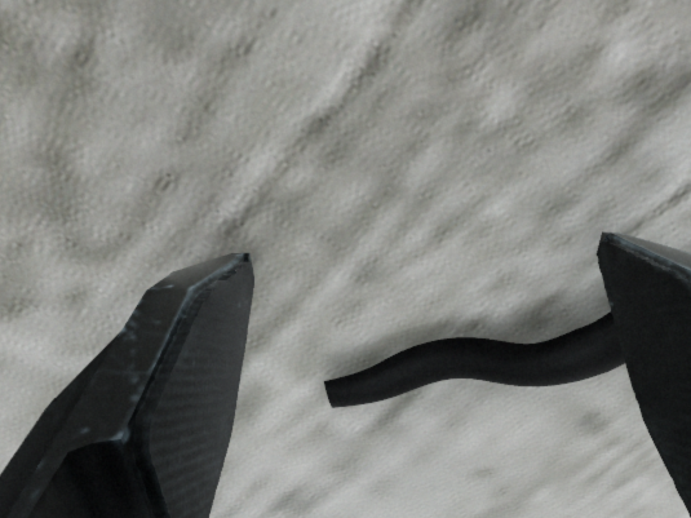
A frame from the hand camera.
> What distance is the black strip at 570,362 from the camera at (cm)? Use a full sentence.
In camera coordinates, the black strip at 570,362 has a depth of 10.8cm.
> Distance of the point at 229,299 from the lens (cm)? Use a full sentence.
In this image, the depth of the point at 229,299 is roughly 8.9cm.
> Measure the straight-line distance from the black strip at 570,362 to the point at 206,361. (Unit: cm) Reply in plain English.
Straight-line distance, the black strip at 570,362 to the point at 206,361: 7.1cm.
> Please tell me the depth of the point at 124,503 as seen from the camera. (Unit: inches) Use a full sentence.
The range from the camera to the point at 124,503 is 2.5in.
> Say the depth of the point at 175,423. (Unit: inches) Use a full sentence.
The camera is separated from the point at 175,423 by 2.6in.
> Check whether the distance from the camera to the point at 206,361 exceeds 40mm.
yes
